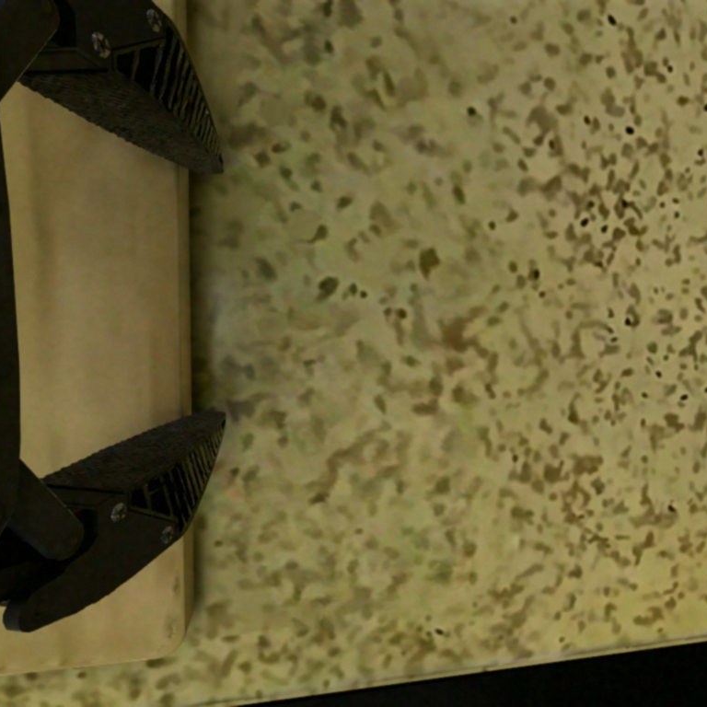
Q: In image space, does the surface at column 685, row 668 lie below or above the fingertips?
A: The surface at column 685, row 668 appears below the fingertips in the picture.
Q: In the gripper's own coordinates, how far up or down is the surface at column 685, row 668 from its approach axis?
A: The up/down move of the end effector in its own frame that lines it up with the surface at column 685, row 668 is 21.3 centimetres down.
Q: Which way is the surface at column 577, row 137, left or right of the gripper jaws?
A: With the gripper as reference, the surface at column 577, row 137 sits to the right.
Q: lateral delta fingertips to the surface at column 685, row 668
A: Centering the tool tip on the surface at column 685, row 668 calls for a sideways translation of 23.1 centimetres right.
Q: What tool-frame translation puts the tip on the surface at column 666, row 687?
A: The move that takes the tool tip to the surface at column 666, row 687, in its own frame, is 22.0 centimetres right, 22.2 centimetres down and 6.3 centimetres forward.
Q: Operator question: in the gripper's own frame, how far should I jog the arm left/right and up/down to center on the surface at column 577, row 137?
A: In gripper coordinates, pointing the fingers straight at the surface at column 577, row 137 calls for a shift of 15.2 centimetres right and 7.5 centimetres up.
